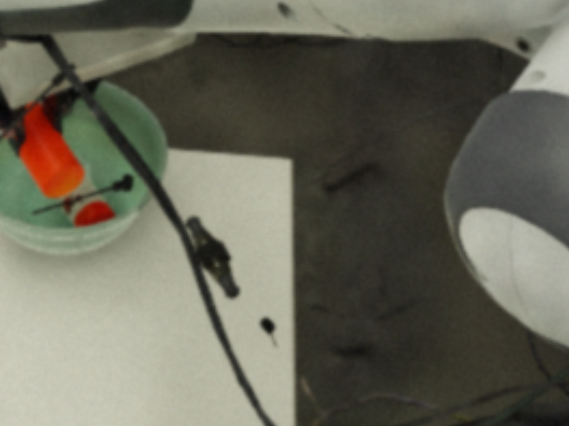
1. How far off is the red toy squeeze bottle at (39, 138) from the point at (279, 285)?
24.3 cm.
2. Along the viewing direction, how far away is the red toy squeeze bottle at (39, 138)?
93.9 cm.
3. Distance, the point at (300, 317) to the point at (218, 261)?
118.2 cm.
4. Next: the point at (486, 31) or the point at (300, 317), which is closer to the camera?
The point at (486, 31).
